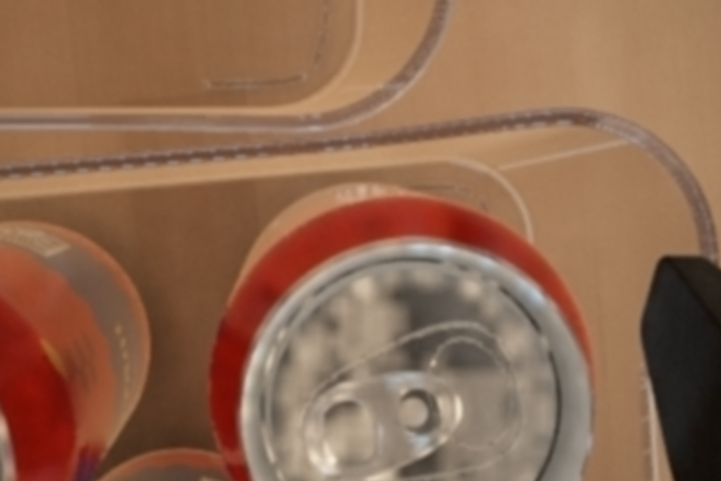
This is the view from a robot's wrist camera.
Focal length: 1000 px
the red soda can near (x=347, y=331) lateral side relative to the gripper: right
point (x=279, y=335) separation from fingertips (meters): 0.062
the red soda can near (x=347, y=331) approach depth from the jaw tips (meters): 0.042
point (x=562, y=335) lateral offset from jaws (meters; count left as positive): -0.048
